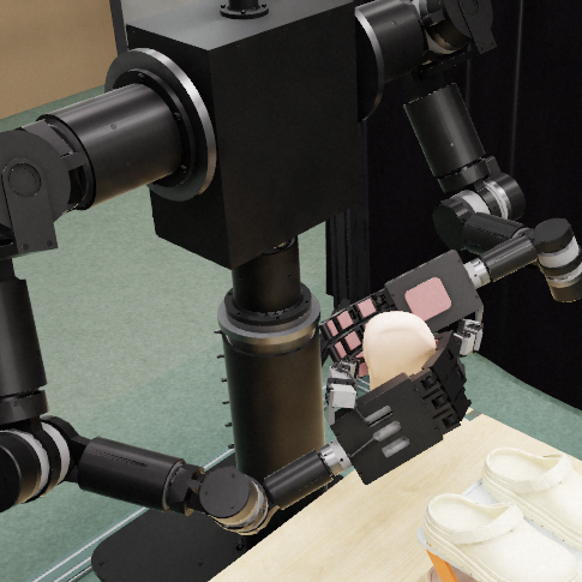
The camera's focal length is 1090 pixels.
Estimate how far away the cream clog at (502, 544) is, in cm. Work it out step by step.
True size ≈ 11.7 cm
Edges: (476, 579), (523, 518)
Apparent size = √((523 − 476)² + (579 − 518)²) = 77 px
Depth = focal length × true size ÷ apparent size = 1090 × 11.7 ÷ 77 = 165.6 cm
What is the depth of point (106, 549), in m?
2.252
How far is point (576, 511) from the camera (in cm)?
167.6
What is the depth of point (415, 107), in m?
2.012
